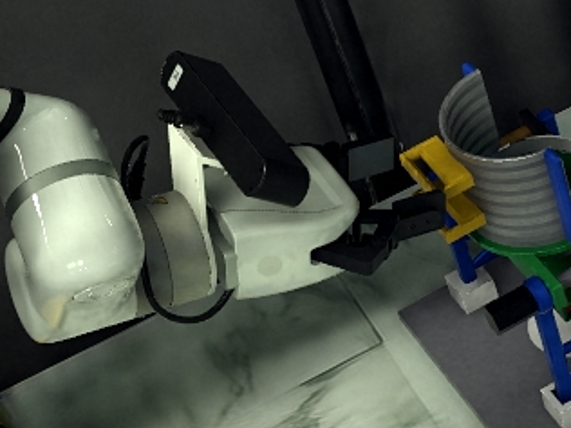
What's the range from the camera to the curved wall panel seen at x=530, y=201?
a) 3.4 feet b) 4.9 feet
b
Which lies at a shorter distance from the camera: the spot at pixel x=358, y=60 or the trestle seen at x=550, y=331?
a) the trestle seen at x=550, y=331 b) the spot at pixel x=358, y=60
a
Quick one: depth of the spot at pixel x=561, y=186?
a) 1.0 feet b) 2.2 feet c) 4.8 feet
c
Which has more distance from the camera: the spot at pixel x=568, y=76 or the spot at pixel x=465, y=111?
a) the spot at pixel x=568, y=76 b) the spot at pixel x=465, y=111
a
